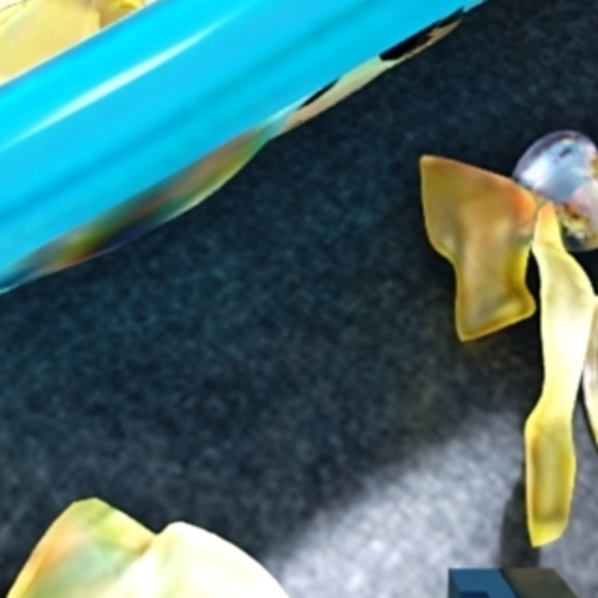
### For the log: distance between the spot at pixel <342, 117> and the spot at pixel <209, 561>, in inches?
3.3 inches.

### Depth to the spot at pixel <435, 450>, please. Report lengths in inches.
5.4 inches.

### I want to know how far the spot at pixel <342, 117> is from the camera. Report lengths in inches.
6.2 inches.

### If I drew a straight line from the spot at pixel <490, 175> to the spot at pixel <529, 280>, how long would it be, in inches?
0.7 inches.

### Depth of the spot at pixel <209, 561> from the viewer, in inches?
3.7 inches.

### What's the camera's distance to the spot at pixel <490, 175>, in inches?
5.5 inches.

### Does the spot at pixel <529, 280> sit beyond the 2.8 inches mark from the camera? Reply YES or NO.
YES.

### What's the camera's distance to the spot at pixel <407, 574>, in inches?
5.1 inches.

